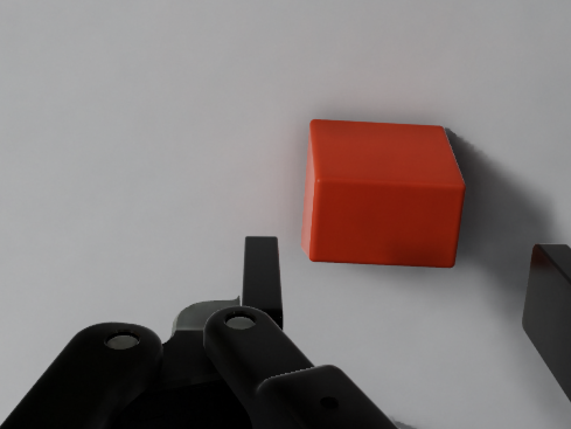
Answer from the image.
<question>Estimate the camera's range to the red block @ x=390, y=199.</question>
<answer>Around 0.197 m.</answer>
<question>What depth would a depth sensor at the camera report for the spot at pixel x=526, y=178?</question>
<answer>Around 0.230 m.</answer>
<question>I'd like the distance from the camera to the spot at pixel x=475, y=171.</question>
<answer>Around 0.229 m.</answer>
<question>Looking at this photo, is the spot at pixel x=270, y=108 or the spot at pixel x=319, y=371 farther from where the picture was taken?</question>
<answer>The spot at pixel x=270, y=108.</answer>
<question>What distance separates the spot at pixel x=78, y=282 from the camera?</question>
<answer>Around 0.237 m.</answer>
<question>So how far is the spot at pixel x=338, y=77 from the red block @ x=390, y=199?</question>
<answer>Around 0.043 m.</answer>
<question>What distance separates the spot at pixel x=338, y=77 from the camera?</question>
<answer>Around 0.218 m.</answer>
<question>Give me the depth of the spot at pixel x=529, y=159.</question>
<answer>Around 0.228 m.</answer>
